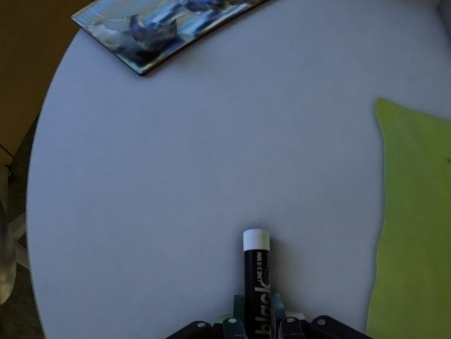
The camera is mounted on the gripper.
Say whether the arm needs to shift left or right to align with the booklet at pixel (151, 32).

left

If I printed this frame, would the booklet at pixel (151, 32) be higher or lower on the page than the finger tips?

higher

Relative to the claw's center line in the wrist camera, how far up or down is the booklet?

up by 24.0 centimetres

